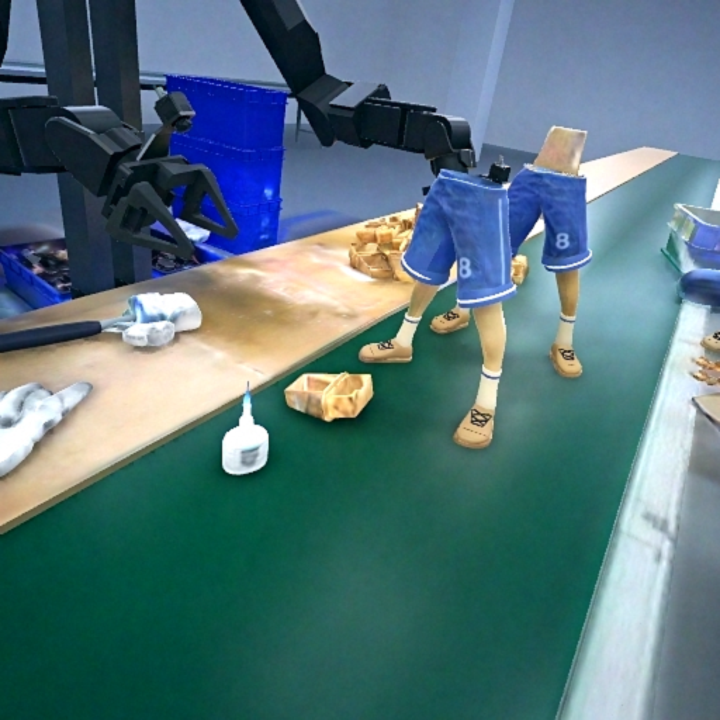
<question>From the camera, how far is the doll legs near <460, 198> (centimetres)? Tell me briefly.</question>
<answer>Roughly 54.0 centimeters.</answer>
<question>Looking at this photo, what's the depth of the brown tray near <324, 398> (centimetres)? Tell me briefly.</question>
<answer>Around 57.8 centimeters.</answer>
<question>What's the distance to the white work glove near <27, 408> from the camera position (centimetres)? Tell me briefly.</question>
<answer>50.6 centimeters.</answer>
